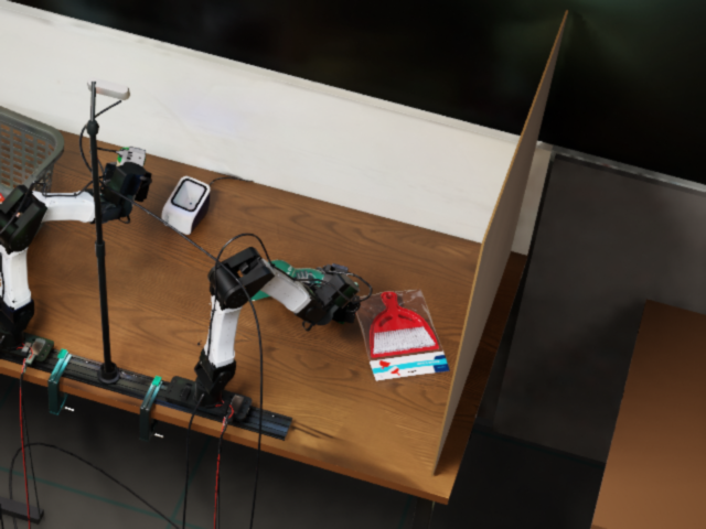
I need to know: is the surface at (x=245, y=393) over 190cm from the camera?
A: No B: Yes
B

How far would I have to move to get from the white barcode scanner at pixel (x=192, y=197) to the gray plastic basket at pixel (x=10, y=120) in a straight line?
A: 51cm B: 35cm
A

Tell me which of the surface at (x=351, y=208) and the surface at (x=41, y=201) is more distant from the lens.
A: the surface at (x=351, y=208) B: the surface at (x=41, y=201)
A

What distance separates the white barcode scanner at pixel (x=192, y=197) from the camera?
A: 467cm B: 331cm C: 659cm
A

Checking: how far is the gray plastic basket at pixel (x=10, y=120) from my camera right now?
A: 449cm B: 664cm
A

I'd like to know the distance between the surface at (x=41, y=201) and the surface at (x=624, y=172).
A: 143cm B: 100cm
A

Quick one: depth of the surface at (x=670, y=392)?
A: 441cm B: 151cm C: 258cm
A

Let me know the depth of the surface at (x=624, y=172).
A: 275cm B: 442cm C: 172cm
B

